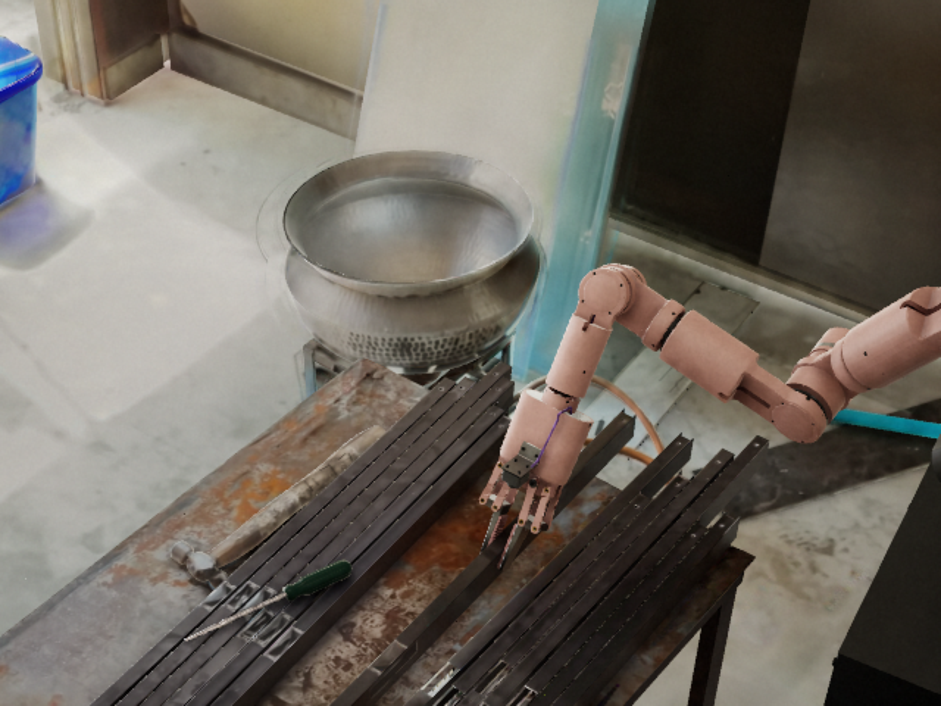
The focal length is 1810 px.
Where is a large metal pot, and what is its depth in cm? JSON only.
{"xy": [421, 234], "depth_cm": 336.8}
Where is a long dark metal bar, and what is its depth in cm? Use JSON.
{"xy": [650, 475], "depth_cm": 221.4}
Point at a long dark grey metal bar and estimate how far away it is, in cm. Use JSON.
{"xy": [428, 631], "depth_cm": 200.4}
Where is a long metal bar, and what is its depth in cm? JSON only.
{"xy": [388, 518], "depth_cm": 214.3}
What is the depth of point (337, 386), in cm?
237.5
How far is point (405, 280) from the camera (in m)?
3.35
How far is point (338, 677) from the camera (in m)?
2.01
